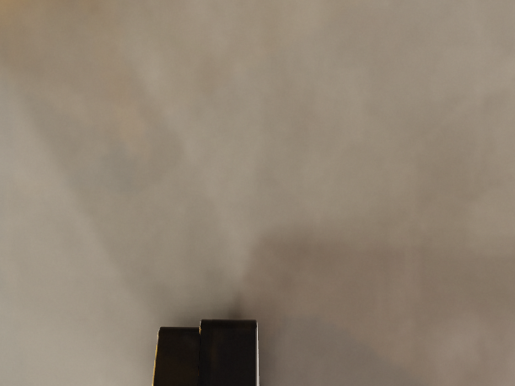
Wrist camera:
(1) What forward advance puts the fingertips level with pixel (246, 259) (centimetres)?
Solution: That'd be 0.7 cm.
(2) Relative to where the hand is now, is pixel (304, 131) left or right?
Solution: Right, no doubt.
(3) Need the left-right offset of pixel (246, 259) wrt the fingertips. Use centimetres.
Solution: Roughly 0.4 cm to the right for pixel (246, 259).
